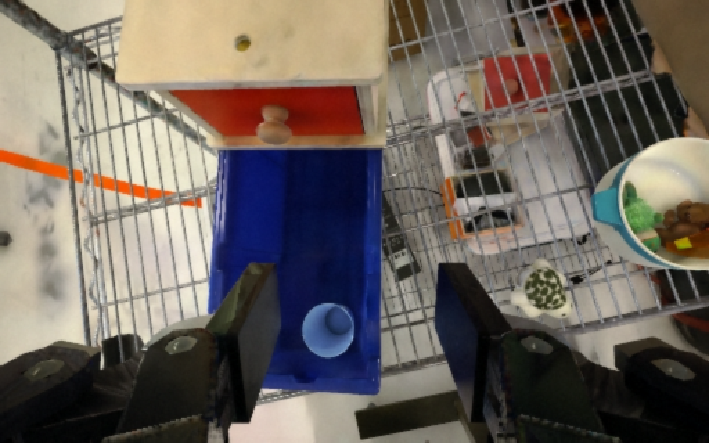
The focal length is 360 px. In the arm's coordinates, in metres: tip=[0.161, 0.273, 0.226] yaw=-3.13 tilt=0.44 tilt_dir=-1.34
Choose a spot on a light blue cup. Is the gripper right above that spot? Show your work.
Light blue cup: at (331, 324)
Going straight down, the gripper lands at: (378, 281)
Offset right in the image ≈ -0.059 m
Offset up in the image ≈ -0.050 m
Image right, in the arm's axes = (cos(yaw), sin(yaw)) = (cos(-3.13), sin(-3.13)) = (-1.000, -0.012)
Image up, in the arm's axes = (-sin(yaw), cos(yaw)) = (0.012, -1.000)
Move = offset right · image right + offset up · image up = -0.059 · (-1.000, -0.012) + (-0.050) · (0.012, -1.000) = (0.058, 0.051) m
New position = tip + move = (0.161, 0.273) + (0.058, 0.051) = (0.219, 0.324) m
Distance to move = √(0.058² + 0.051²) = 0.077 m
Lined up (within 0.02 m)? 0.077 ≥ 0.02, so no
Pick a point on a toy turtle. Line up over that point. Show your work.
Toy turtle: at (537, 287)
Going straight down, the gripper lands at: (378, 281)
Offset right in the image ≈ 0.158 m
Offset up in the image ≈ -0.007 m
Image right, in the arm's axes = (cos(yaw), sin(yaw)) = (cos(-3.13), sin(-3.13)) = (-1.000, -0.012)
Image up, in the arm's axes = (-sin(yaw), cos(yaw)) = (0.012, -1.000)
Move = offset right · image right + offset up · image up = 0.158 · (-1.000, -0.012) + (-0.007) · (0.012, -1.000) = (-0.158, 0.005) m
New position = tip + move = (0.161, 0.273) + (-0.158, 0.005) = (0.003, 0.278) m
Distance to move = √((-0.158)² + 0.005²) = 0.158 m
Lined up already (within 0.02 m)? 0.158 ≥ 0.02, so no
